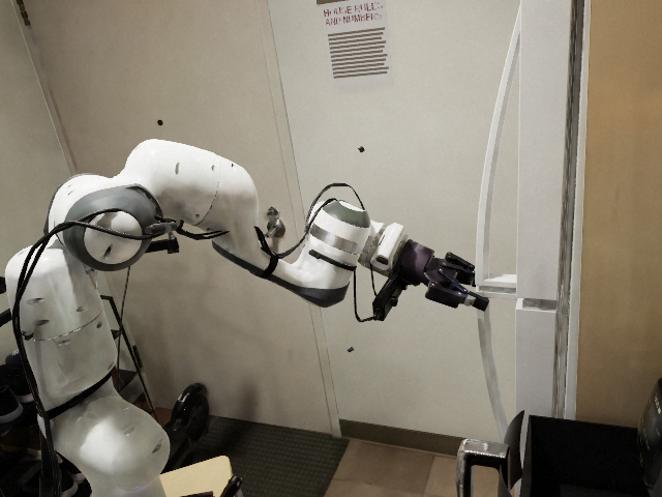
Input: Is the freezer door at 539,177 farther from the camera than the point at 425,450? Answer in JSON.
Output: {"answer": false}
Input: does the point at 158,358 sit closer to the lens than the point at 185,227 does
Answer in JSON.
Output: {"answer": false}
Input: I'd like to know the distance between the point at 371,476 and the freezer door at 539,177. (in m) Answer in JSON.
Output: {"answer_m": 1.66}
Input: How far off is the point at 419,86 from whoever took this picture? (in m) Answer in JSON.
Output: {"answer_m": 1.69}
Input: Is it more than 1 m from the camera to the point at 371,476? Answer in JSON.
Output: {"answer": true}
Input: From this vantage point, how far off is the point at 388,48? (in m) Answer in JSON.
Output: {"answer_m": 1.67}
